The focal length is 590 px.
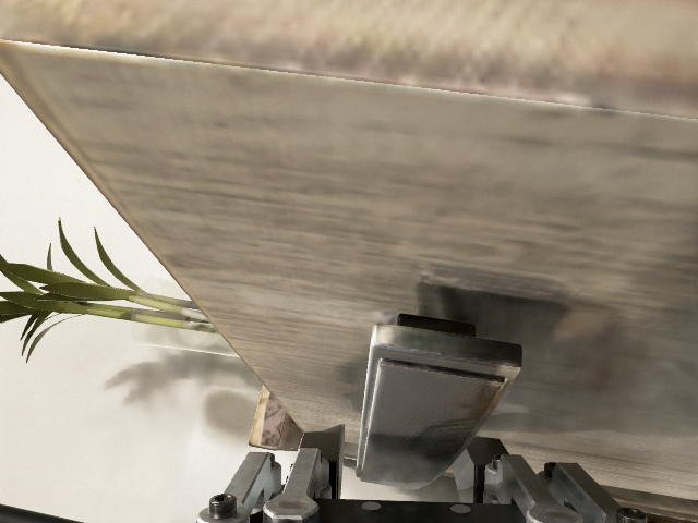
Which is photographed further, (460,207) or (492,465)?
(492,465)

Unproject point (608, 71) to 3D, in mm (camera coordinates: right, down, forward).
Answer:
(22, -16, 50)

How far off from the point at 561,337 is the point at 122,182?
0.077 m

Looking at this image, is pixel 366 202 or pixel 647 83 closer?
pixel 647 83

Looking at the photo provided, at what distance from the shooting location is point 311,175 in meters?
0.067

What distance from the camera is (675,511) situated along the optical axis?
34.0 centimetres

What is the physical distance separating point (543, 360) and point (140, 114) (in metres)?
0.093

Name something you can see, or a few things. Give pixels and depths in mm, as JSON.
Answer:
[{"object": "green plant stems", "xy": [62, 288], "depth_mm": 634}]

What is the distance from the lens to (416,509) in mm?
131

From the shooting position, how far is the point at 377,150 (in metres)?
0.060

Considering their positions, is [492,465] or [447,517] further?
[492,465]

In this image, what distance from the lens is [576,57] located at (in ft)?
0.167

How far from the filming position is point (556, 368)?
0.126 metres

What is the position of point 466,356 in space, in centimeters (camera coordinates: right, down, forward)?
(1.7, 1.4, 8.5)

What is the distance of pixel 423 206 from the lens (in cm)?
6.9

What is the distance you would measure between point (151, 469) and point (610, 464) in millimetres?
630

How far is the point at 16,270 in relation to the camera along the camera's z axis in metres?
0.649

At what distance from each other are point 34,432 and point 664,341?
2.721ft
